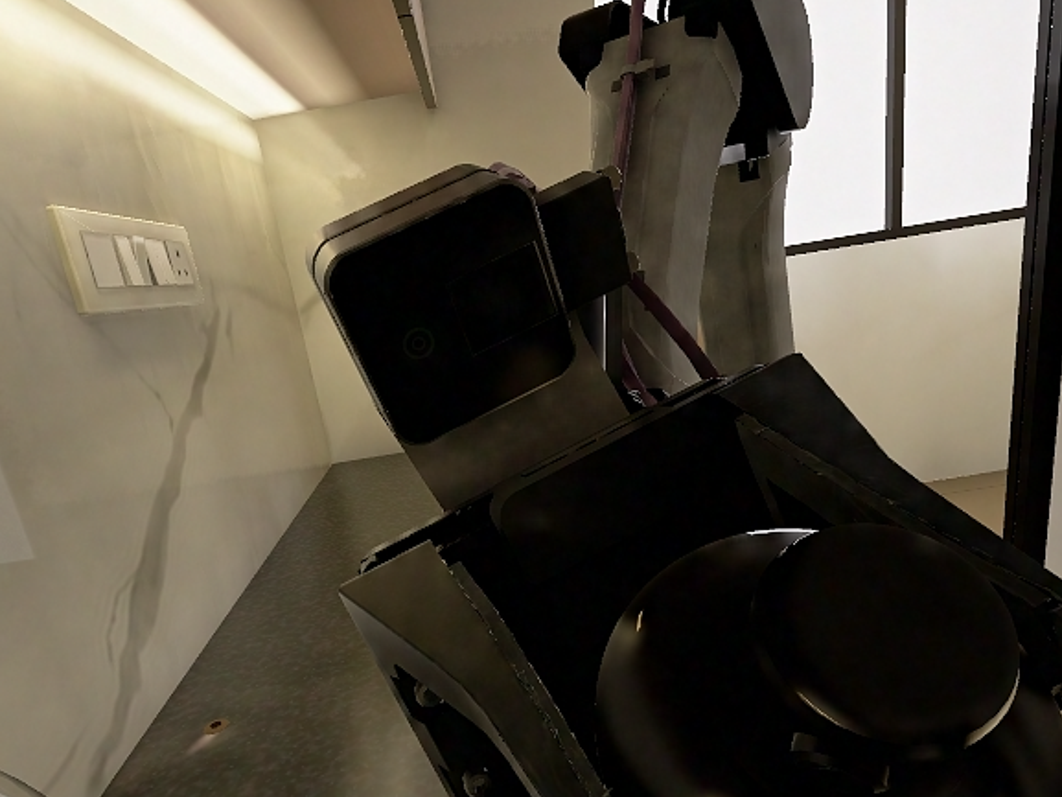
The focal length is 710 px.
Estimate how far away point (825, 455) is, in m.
0.118
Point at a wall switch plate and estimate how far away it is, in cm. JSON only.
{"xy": [115, 277], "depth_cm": 63.3}
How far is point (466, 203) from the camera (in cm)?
12.2
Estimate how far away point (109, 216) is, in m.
0.643
